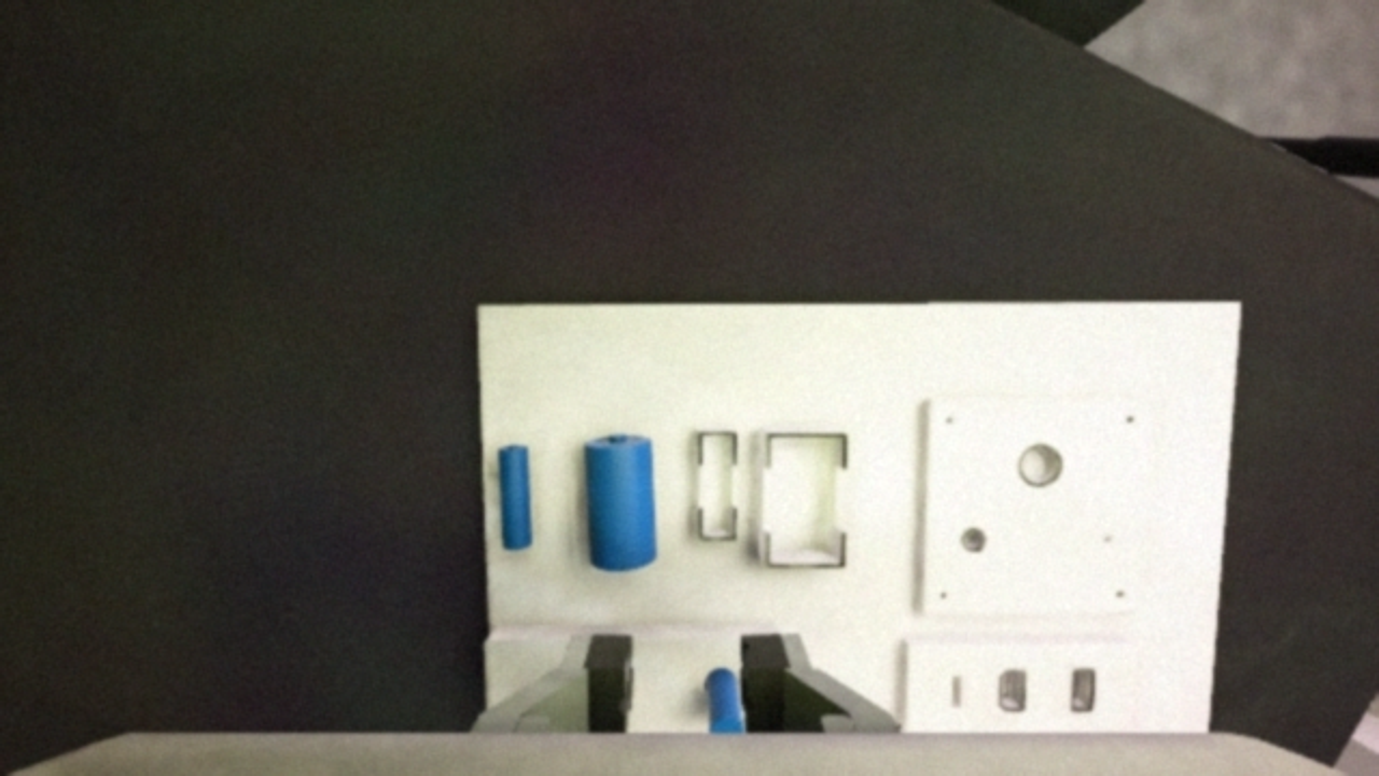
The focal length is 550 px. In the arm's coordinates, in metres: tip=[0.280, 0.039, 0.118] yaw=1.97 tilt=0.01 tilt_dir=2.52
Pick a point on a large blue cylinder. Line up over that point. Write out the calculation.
Large blue cylinder: at (625, 533)
Going straight down, the gripper lands at: (686, 498)
Offset right in the image ≈ -0.028 m
Offset up in the image ≈ -0.007 m
Image right, in the arm's axes = (cos(yaw), sin(yaw)) = (cos(1.97), sin(1.97)) = (-0.389, 0.921)
Image up, in the arm's axes = (-sin(yaw), cos(yaw)) = (-0.921, -0.389)
Move = offset right × image right + offset up × image up = -0.028 × (-0.389, 0.921) + (-0.007) × (-0.921, -0.389) = (0.017, -0.023) m
Target = tip + move = (0.280, 0.039) + (0.017, -0.023) = (0.297, 0.016) m
Length of the move = √(0.017² + (-0.023)²) = 0.029 m
Lined up before the move (within 0.02 m)? 0.029 ≥ 0.02, so no
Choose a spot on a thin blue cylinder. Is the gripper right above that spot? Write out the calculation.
Thin blue cylinder: at (516, 505)
Going straight down, the gripper lands at: (686, 498)
Offset right in the image ≈ -0.083 m
Offset up in the image ≈ 0.001 m
Image right, in the arm's axes = (cos(yaw), sin(yaw)) = (cos(1.97), sin(1.97)) = (-0.389, 0.921)
Image up, in the arm's axes = (-sin(yaw), cos(yaw)) = (-0.921, -0.389)
Move = offset right × image right + offset up × image up = -0.083 × (-0.389, 0.921) + 0.001 × (-0.921, -0.389) = (0.031, -0.077) m
Target = tip + move = (0.280, 0.039) + (0.031, -0.077) = (0.311, -0.038) m
Length of the move = √(0.031² + (-0.077)²) = 0.083 m
Lined up (within 0.02 m)? 0.083 ≥ 0.02, so no
